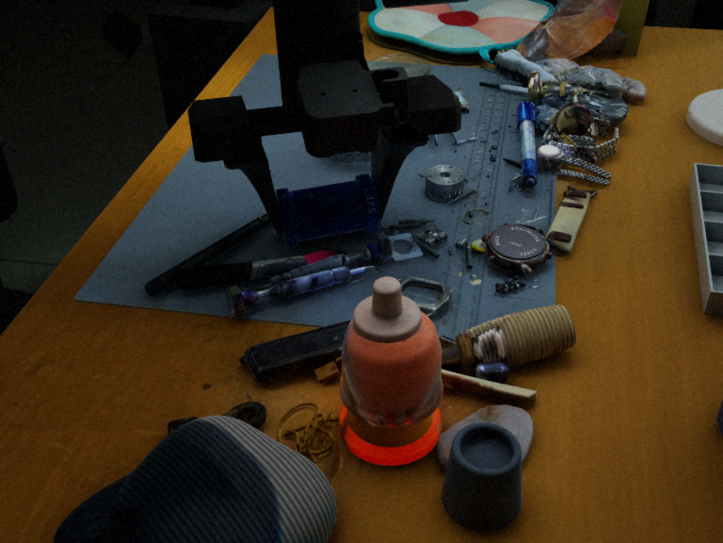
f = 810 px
Checking: how far is the orange container seen at <386, 356> from my camera right now (millimetres)? Leave out the unit. 405
Between pixel <689, 436> and the round watch seen at <517, 248>, which is further from where the shot was taken? round watch seen at <517, 248>
pixel <464, 438> further than 1000 millimetres from cam
Reply YES or NO. NO.
The marker pen seen at <528, 146> or the awl seen at <483, 340>: which one is nearer the camera? awl
Which of the two, pixel <623, 53> or pixel <265, 133>, is further from the camera? pixel <623, 53>
What's the range from the camera to pixel <232, 494> (millimetres)? Leave out the unit. 380
